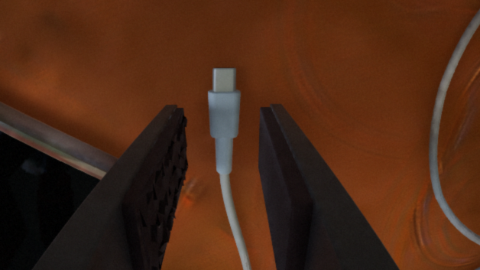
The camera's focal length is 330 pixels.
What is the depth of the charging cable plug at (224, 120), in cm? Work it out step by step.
True size ≈ 3.4 cm
Opposite edges: (224, 67), (224, 174)
Apparent size = 174 − 67 = 107 px
Depth = focal length × true size / apparent size = 330 × 3.4 / 107 = 10.5 cm
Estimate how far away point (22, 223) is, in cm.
10.5
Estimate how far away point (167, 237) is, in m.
0.06
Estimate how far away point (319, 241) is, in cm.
4.1
